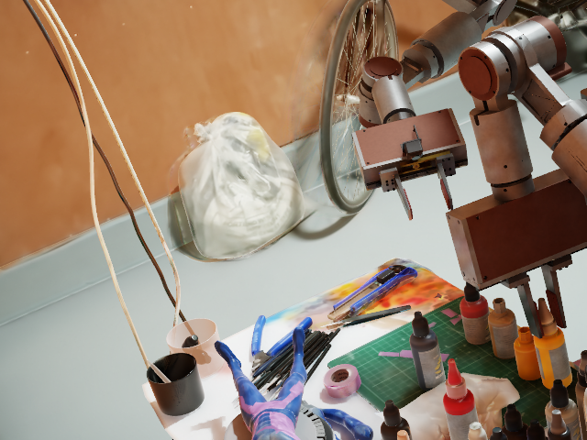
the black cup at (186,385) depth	1.60 metres
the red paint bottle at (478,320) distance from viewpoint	1.58 metres
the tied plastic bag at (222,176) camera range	3.35 metres
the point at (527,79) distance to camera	1.35 metres
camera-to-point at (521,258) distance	1.39 metres
